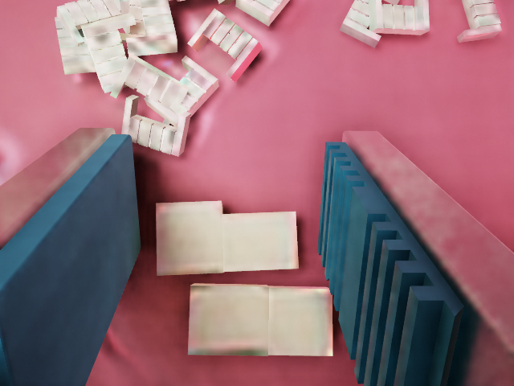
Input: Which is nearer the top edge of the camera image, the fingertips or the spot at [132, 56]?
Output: The spot at [132, 56]
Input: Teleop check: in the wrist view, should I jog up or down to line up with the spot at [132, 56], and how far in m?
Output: Up 0.022 metres
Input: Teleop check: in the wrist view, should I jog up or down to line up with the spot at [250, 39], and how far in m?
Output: Up 0.025 metres
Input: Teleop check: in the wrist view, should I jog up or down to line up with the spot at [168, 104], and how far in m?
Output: Up 0.014 metres
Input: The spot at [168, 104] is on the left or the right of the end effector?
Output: Left
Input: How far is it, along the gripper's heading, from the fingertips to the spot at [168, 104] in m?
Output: ~0.009 metres
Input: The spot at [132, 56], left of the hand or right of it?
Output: Left
